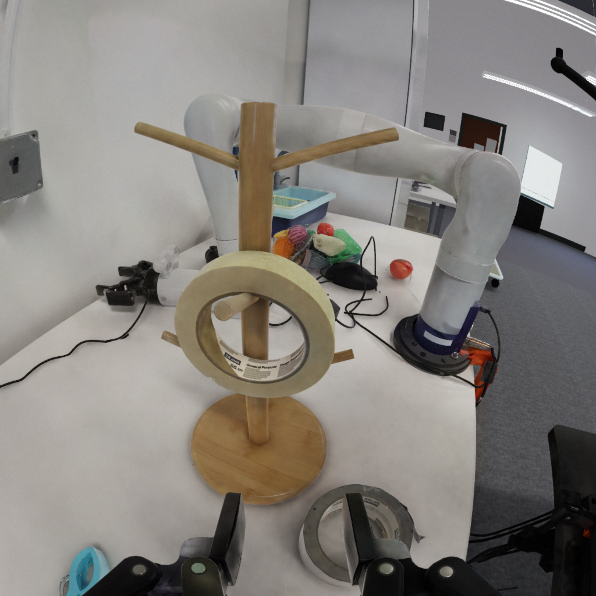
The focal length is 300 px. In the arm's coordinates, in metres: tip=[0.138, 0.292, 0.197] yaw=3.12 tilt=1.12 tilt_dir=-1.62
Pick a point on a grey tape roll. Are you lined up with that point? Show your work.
Grey tape roll: pixel (335, 575)
Going straight down, the gripper lands at: (282, 563)
Offset right in the image ≈ 0.042 m
Offset up in the image ≈ -0.019 m
Image right, in the arm's axes = (cos(yaw), sin(yaw)) = (cos(3.12), sin(3.12)) = (-1.000, 0.022)
Image up, in the arm's axes = (-sin(yaw), cos(yaw)) = (-0.022, -1.000)
Move = offset right * image right + offset up * image up = 0.042 * (-1.000, 0.022) + (-0.019) * (-0.022, -1.000) = (-0.042, 0.020) m
New position = tip + move = (0.138, 0.292) + (-0.042, 0.020) = (0.096, 0.312) m
Distance to move = sqrt((-0.042)^2 + 0.020^2) = 0.047 m
Lined up (within 0.02 m)? 0.047 >= 0.02, so no
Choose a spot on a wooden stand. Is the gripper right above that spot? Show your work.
Wooden stand: pixel (245, 449)
Going straight down, the gripper lands at: (282, 563)
Offset right in the image ≈ -0.047 m
Offset up in the image ≈ 0.129 m
Image right, in the arm's axes = (cos(yaw), sin(yaw)) = (cos(3.12), sin(3.12)) = (-1.000, 0.022)
Image up, in the arm's axes = (-sin(yaw), cos(yaw)) = (-0.022, -1.000)
Move = offset right * image right + offset up * image up = -0.047 * (-1.000, 0.022) + 0.129 * (-0.022, -1.000) = (0.044, -0.130) m
New position = tip + move = (0.138, 0.292) + (0.044, -0.130) = (0.182, 0.162) m
Distance to move = sqrt(0.044^2 + (-0.130)^2) = 0.137 m
Lined up (within 0.02 m)? 0.137 >= 0.02, so no
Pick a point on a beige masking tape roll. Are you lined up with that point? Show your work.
Beige masking tape roll: pixel (297, 378)
Going straight down, the gripper lands at: (282, 563)
Offset right in the image ≈ 0.003 m
Offset up in the image ≈ 0.108 m
Image right, in the arm's axes = (cos(yaw), sin(yaw)) = (cos(3.12), sin(3.12)) = (-1.000, 0.022)
Image up, in the arm's axes = (-sin(yaw), cos(yaw)) = (-0.022, -1.000)
Move = offset right * image right + offset up * image up = 0.003 * (-1.000, 0.022) + 0.108 * (-0.022, -1.000) = (-0.005, -0.108) m
New position = tip + move = (0.138, 0.292) + (-0.005, -0.108) = (0.133, 0.184) m
Distance to move = sqrt((-0.005)^2 + (-0.108)^2) = 0.108 m
Lined up (within 0.02 m)? 0.108 >= 0.02, so no
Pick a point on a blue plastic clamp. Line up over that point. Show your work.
Blue plastic clamp: pixel (100, 566)
Going straight down, the gripper lands at: (282, 563)
Offset right in the image ≈ -0.171 m
Offset up in the image ≈ -0.046 m
Image right, in the arm's axes = (cos(yaw), sin(yaw)) = (cos(3.12), sin(3.12)) = (-1.000, 0.022)
Image up, in the arm's axes = (-sin(yaw), cos(yaw)) = (-0.022, -1.000)
Move = offset right * image right + offset up * image up = -0.171 * (-1.000, 0.022) + (-0.046) * (-0.022, -1.000) = (0.172, 0.042) m
New position = tip + move = (0.138, 0.292) + (0.172, 0.042) = (0.310, 0.334) m
Distance to move = sqrt(0.172^2 + 0.042^2) = 0.177 m
Already lined up (within 0.02 m)? 0.177 >= 0.02, so no
